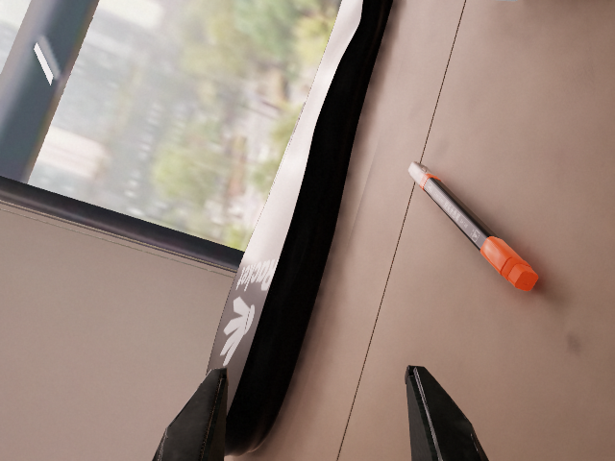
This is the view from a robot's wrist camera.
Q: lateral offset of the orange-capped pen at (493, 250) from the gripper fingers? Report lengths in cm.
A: right by 8.3 cm
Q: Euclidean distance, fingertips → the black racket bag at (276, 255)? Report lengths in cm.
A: approx. 35.2 cm
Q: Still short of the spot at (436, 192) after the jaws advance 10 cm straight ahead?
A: yep
